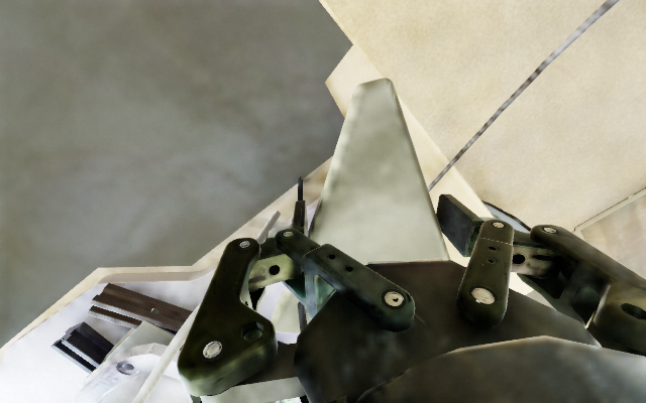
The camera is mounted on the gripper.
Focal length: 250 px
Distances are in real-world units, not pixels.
(1) Quick check: how far is the spot at (204,93) from the spot at (631,63)?
Solution: 1414 millimetres
(2) Say which is nearer to the lens: the spot at (281,356) or the spot at (631,63).
Solution: the spot at (281,356)
(3) If I'm looking through this camera, how far away is the spot at (389,387)?
Solution: 41 millimetres
(4) In this image, is the spot at (204,93) over 90 millimetres away from the camera? Answer yes or no.
Solution: yes
(5) Looking at this photo, is the spot at (329,362) or the spot at (261,282) farther from where the picture was taken?
Solution: the spot at (261,282)
(6) The spot at (355,356) is how far from the camera?
Solution: 64 millimetres
(7) Can you estimate how far the spot at (389,387) is from the spot at (261,282)?
Solution: 81 millimetres
